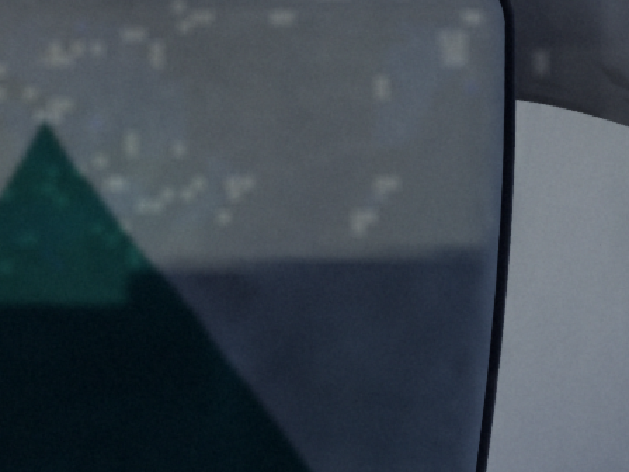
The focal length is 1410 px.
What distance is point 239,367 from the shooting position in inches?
5.04

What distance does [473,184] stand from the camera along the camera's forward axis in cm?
12.2

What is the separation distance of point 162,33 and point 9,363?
0.035m

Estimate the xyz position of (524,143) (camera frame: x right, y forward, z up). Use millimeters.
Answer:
(48, 330, 21)

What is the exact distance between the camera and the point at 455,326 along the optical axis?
5.04 inches

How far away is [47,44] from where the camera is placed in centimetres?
11.4

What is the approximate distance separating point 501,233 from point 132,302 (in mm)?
33

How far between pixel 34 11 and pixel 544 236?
0.798 ft

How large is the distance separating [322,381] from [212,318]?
0.040ft

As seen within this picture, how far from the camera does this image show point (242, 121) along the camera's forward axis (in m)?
0.117

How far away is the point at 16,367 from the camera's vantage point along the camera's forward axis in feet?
0.418

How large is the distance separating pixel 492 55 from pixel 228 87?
0.071 ft

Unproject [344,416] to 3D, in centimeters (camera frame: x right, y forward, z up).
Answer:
(0.3, 13.2, -1.7)

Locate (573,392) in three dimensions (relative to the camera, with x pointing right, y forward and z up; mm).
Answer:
(66, 366, -40)

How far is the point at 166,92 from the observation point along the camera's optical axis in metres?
0.115

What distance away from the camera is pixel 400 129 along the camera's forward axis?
0.390 ft

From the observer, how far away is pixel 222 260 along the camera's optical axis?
12.2 centimetres

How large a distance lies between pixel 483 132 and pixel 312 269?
0.019 meters
